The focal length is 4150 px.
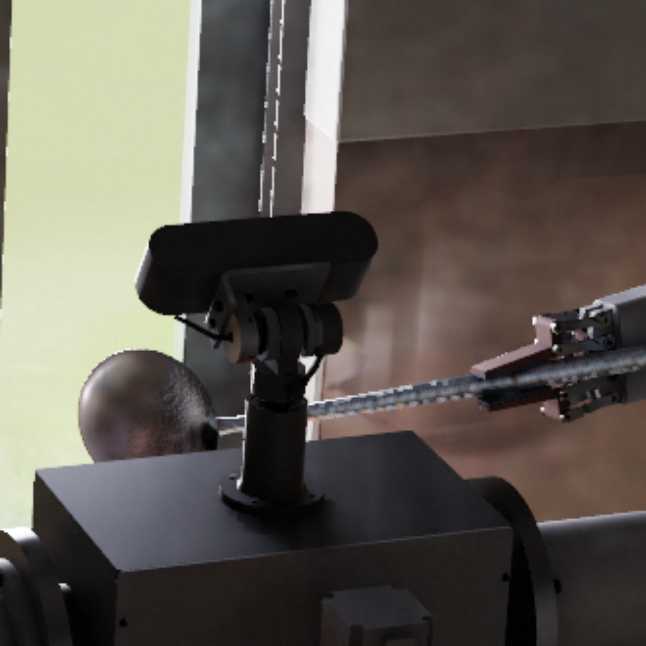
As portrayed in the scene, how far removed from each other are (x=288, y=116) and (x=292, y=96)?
0.70 inches

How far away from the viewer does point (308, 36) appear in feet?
11.673

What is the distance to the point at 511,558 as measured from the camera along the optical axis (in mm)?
2726

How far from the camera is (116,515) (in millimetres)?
2640

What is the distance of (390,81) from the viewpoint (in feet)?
11.553

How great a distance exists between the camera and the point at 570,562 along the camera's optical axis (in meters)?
2.756

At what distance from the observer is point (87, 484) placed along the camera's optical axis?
2684mm

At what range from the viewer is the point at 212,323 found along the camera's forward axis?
2641 mm

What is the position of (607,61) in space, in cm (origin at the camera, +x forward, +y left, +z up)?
(359.5, -24.7, 22.7)

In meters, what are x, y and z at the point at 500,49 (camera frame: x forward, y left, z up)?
(3.551, -0.152, 0.234)

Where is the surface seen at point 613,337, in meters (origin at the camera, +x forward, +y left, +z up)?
(3.302, -0.231, -0.012)

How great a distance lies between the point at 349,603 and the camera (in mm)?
2533

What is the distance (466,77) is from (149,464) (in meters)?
0.913

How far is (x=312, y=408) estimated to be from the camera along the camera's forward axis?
3.247 meters
